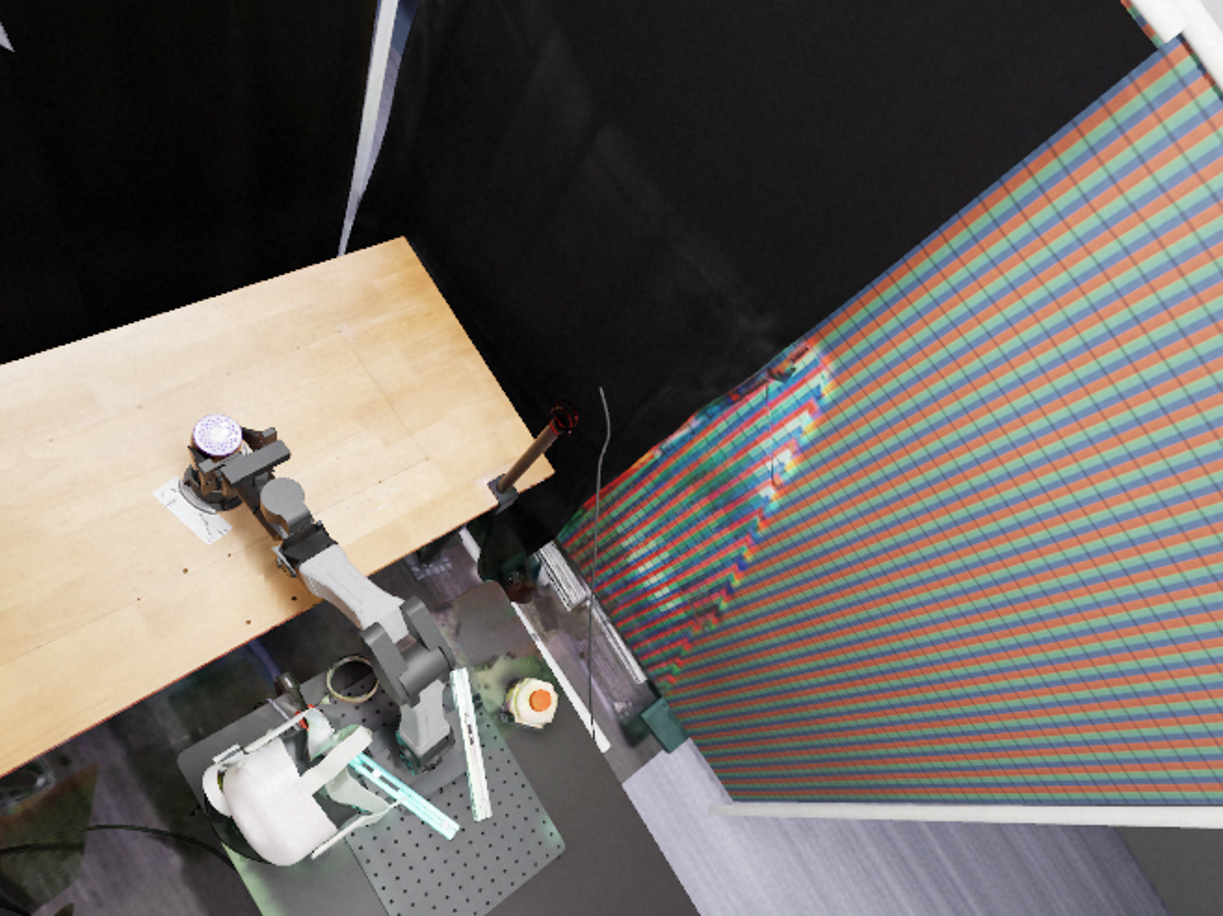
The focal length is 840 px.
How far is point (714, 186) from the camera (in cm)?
124.6
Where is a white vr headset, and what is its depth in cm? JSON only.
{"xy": [294, 825], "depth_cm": 116.9}
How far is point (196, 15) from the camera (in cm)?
132.1
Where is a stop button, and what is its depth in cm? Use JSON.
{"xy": [539, 695], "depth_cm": 151.4}
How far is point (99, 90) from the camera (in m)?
1.357
